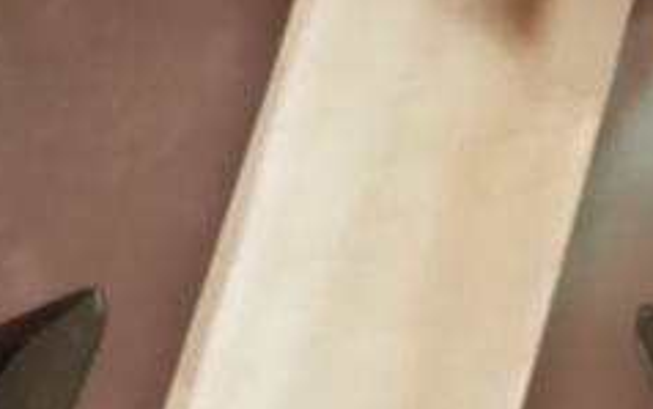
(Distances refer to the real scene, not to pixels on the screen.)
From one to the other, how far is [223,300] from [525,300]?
0.052m

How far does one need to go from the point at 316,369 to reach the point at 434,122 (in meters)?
0.048

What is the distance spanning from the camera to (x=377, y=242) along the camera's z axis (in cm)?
14.8

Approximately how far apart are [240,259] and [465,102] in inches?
1.90

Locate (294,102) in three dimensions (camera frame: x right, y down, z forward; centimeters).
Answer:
(-0.6, -1.8, 15.6)

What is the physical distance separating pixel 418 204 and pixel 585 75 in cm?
3.6

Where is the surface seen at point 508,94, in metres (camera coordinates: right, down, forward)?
(0.031, -0.019, 0.151)

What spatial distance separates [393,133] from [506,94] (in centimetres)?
2.0

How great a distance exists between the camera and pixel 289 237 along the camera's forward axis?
0.151m

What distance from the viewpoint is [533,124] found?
0.149 metres

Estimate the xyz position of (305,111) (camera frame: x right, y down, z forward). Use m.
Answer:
(-0.004, -0.017, 0.156)

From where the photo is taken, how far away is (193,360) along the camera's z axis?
0.490ft

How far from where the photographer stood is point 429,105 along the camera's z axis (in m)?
0.152

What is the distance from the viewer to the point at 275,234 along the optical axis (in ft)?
0.497

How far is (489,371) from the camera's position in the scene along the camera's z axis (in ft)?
0.462

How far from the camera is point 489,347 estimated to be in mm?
142

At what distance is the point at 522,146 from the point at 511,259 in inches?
0.77

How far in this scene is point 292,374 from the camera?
5.75 inches
